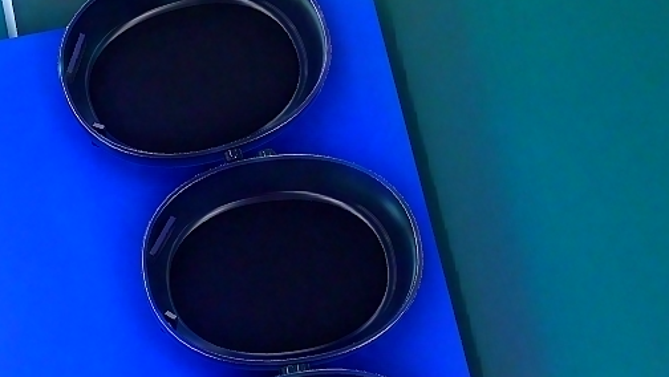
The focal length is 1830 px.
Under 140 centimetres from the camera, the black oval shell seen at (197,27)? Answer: Yes.
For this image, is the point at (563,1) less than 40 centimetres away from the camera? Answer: No.
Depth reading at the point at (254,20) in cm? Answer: 68.3 centimetres.
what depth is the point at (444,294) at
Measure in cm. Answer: 65.6 centimetres.
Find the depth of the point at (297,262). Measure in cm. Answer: 65.2 centimetres.
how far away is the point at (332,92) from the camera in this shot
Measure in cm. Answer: 67.8 centimetres.
